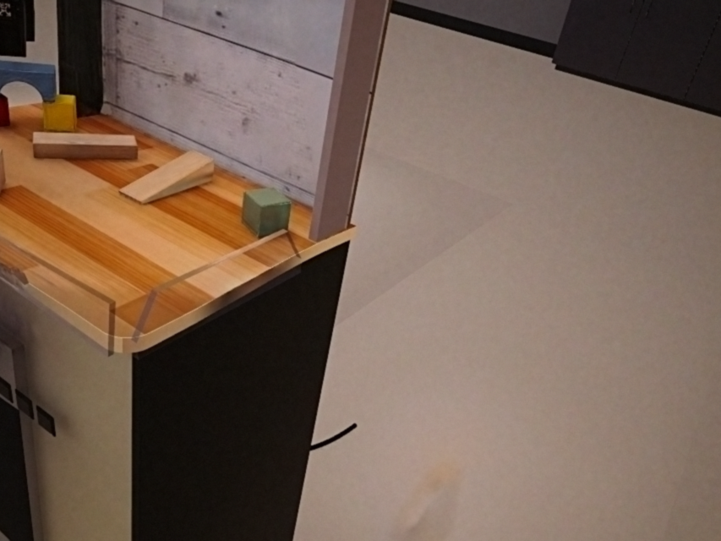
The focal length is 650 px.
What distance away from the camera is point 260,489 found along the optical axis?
0.648 meters

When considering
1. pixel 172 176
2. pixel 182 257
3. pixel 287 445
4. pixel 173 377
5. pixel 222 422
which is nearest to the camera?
pixel 173 377

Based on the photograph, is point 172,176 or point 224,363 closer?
point 224,363

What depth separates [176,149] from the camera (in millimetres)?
662

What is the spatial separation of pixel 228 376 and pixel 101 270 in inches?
5.00

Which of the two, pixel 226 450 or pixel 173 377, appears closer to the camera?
pixel 173 377

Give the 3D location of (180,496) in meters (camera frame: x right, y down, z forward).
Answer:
(-0.146, 0.182, 0.521)

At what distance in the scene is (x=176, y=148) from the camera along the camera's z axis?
66.4 cm

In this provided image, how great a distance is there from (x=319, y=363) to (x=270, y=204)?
191mm

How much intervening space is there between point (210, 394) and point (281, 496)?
0.851 ft

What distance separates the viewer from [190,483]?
52.6 centimetres

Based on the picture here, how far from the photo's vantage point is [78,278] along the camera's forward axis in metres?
0.436

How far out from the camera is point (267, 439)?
61.3cm

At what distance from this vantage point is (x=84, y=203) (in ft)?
1.734

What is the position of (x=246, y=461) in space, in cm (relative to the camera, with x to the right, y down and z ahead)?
(-10.5, 17.5, 59.5)

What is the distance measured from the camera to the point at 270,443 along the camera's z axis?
0.624 metres

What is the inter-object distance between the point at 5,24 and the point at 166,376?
1.184ft
